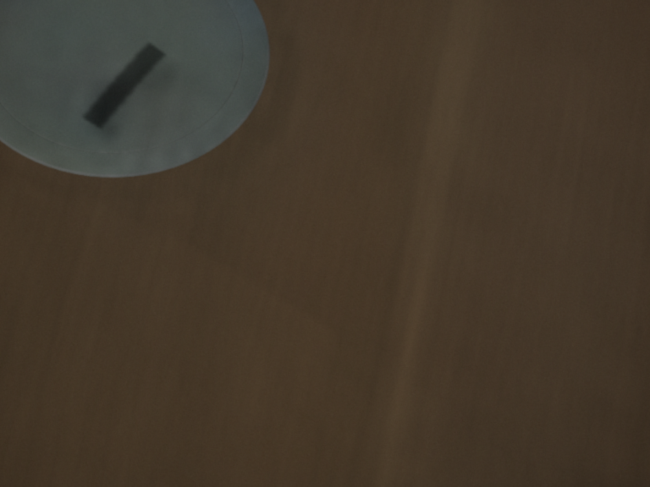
**Question:** Checking: how far is the spot at column 530, row 79 from my camera right now in m? A rough figure will do.
**Answer:** 0.50 m

**Question:** Give the depth of the spot at column 398, row 290 relative to the camera. (in m) A rough figure will do.
**Answer:** 0.47 m

**Question:** What depth would a depth sensor at the camera report for the spot at column 180, row 484 in m? A rough figure will do.
**Answer:** 0.44 m

